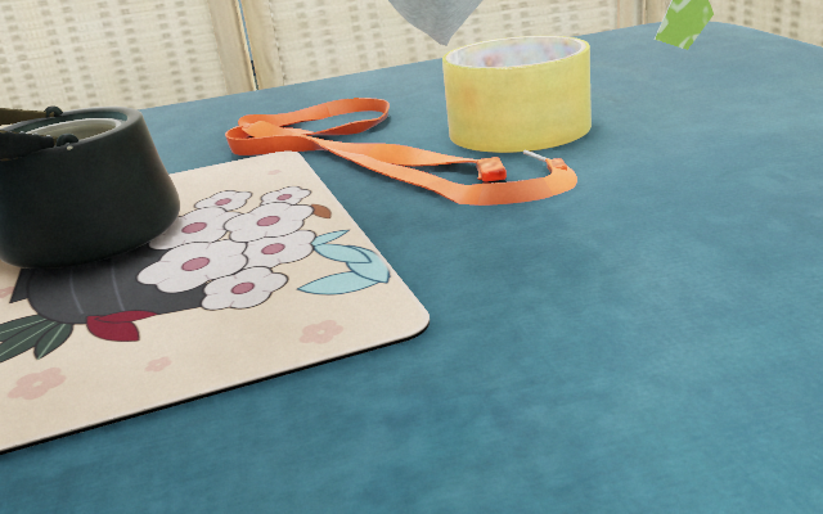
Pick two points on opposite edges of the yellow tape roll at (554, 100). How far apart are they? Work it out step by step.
Actual size ≈ 8.6 cm
Edge pixels: (446, 99), (590, 88)
Apparent size = √((590 - 446)² + (99 - 88)²) = 144 px
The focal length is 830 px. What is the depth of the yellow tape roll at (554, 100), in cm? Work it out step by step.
Distance = focal length · actual size / apparent size = 830 · 8.6 / 144 = 49.6 cm
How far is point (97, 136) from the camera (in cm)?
38.8
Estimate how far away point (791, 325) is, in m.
0.290
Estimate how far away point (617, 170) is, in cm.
44.7
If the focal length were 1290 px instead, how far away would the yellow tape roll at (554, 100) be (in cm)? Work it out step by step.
Distance = focal length · actual size / apparent size = 1290 · 8.6 / 144 = 77.0 cm
